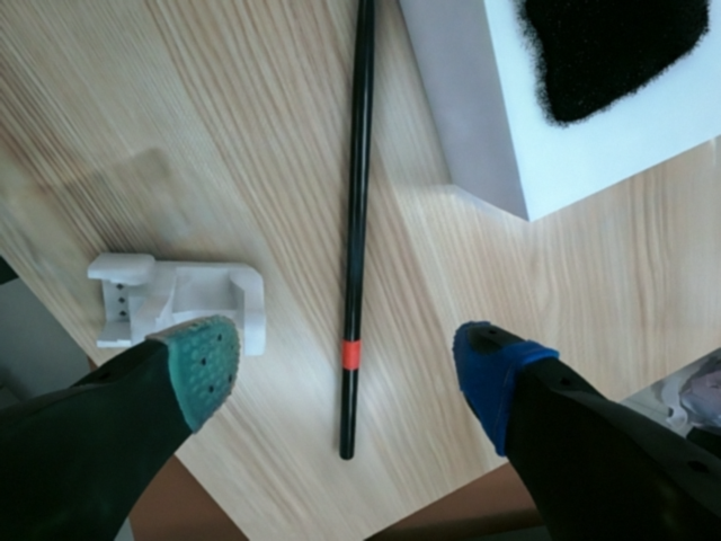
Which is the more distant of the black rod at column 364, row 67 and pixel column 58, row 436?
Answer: black rod at column 364, row 67
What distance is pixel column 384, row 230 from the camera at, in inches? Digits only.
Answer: 9.5
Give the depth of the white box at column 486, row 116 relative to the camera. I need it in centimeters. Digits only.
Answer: 16.6
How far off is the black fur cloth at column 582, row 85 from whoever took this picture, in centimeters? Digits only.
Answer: 15.2
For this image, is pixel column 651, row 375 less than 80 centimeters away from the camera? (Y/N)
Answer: Y.
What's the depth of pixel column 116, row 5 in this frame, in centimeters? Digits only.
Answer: 17.2
